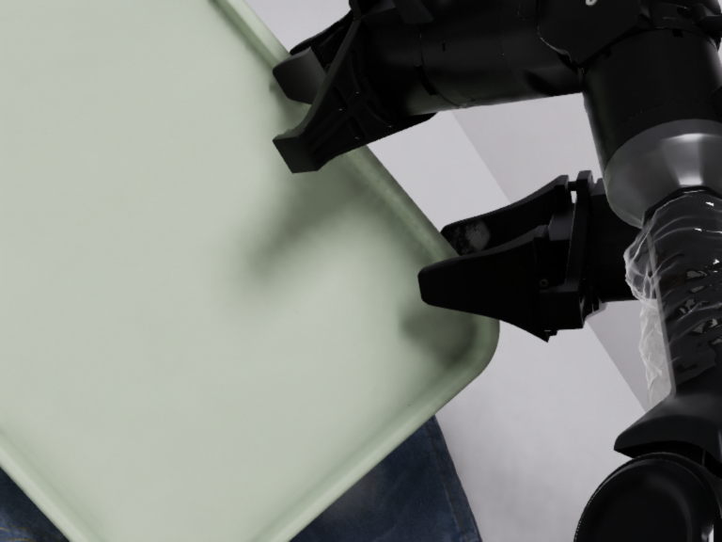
(1) hey which is further back, pixel (397, 194) or pixel (435, 128)
Solution: Pixel (435, 128)
(2) How much distance separates the camera from pixel (604, 445)? Spell it out.
Solution: One hundred thirty-seven centimetres
(3) What depth does the camera see pixel (173, 326) at? Spell it out.
Solution: Eighty-four centimetres
(4) Check if pixel (577, 265) is closer to camera than pixel (619, 168).
Solution: Nope
(5) what depth is pixel (693, 102) at
Spell it out.
Solution: Fifty-eight centimetres
(6) Kindly provide the distance between pixel (619, 168) and pixel (173, 326). Spell it out.
Solution: Thirty-three centimetres
